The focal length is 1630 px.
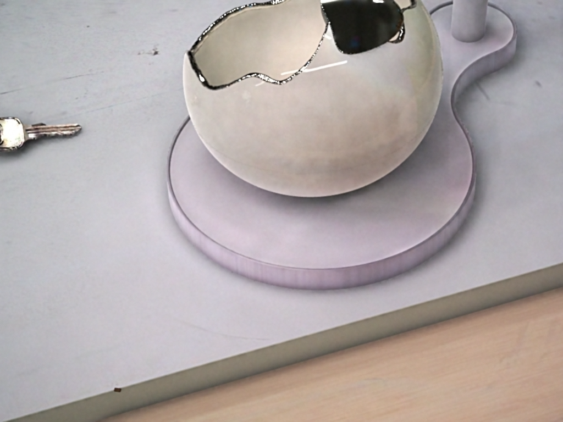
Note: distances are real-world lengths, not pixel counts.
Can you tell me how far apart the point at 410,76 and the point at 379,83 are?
20 millimetres

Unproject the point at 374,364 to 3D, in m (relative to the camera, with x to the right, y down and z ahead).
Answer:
(0.047, 0.077, 0.820)

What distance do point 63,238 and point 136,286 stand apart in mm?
55

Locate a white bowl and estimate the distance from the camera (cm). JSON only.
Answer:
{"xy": [289, 93], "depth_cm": 78.9}

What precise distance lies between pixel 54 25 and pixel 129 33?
0.048 metres

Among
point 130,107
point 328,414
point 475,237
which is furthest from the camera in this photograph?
point 130,107

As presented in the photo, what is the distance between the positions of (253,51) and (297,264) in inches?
5.57

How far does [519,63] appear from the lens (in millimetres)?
960

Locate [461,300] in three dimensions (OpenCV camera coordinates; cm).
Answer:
(9.2, 4.6, 83.3)

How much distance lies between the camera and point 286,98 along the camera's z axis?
78.9 centimetres

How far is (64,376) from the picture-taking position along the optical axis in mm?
796

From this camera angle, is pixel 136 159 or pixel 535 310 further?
pixel 136 159

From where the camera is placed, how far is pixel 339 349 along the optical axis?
2.711ft

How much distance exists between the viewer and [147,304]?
82.9cm

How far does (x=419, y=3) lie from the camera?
2.723 feet

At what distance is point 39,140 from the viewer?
92.4 centimetres

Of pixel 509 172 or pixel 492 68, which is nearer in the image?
pixel 509 172

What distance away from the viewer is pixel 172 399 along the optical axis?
80.8 cm
